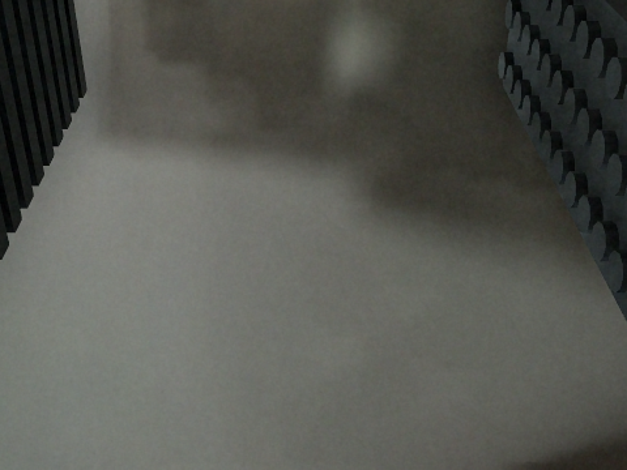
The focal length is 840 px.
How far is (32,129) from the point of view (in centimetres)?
7.9

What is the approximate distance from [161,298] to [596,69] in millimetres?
78

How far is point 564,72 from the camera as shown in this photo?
7.6cm

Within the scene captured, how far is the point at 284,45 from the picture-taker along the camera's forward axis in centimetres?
11.7

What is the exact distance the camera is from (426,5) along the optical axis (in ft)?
0.380

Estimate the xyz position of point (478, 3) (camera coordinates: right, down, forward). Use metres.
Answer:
(0.023, -0.032, 0.116)

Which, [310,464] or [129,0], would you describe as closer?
[129,0]

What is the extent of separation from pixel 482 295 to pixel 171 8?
62 millimetres

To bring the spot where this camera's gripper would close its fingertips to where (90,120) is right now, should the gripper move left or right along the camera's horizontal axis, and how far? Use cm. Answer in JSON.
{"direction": "left", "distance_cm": 2.9}

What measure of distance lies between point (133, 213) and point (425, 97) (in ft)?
0.149

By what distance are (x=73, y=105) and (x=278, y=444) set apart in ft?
0.219

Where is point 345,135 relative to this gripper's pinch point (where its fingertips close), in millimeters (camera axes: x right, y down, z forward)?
(7, 13, 22)

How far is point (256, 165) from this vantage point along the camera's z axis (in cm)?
12.2

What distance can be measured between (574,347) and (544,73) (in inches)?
2.45

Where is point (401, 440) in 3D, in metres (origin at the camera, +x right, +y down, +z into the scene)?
(0.014, 0.033, 0.135)

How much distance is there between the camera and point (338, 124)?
0.120 m

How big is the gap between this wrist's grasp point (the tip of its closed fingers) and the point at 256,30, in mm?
19

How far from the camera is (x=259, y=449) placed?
0.442ft

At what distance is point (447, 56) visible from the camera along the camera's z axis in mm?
118

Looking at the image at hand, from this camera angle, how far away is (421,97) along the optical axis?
0.392 ft

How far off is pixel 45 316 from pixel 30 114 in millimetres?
56

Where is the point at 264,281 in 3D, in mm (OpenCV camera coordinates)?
(-7, 7, 127)

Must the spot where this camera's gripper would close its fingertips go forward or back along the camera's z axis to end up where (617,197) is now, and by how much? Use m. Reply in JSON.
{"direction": "back", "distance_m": 0.032}
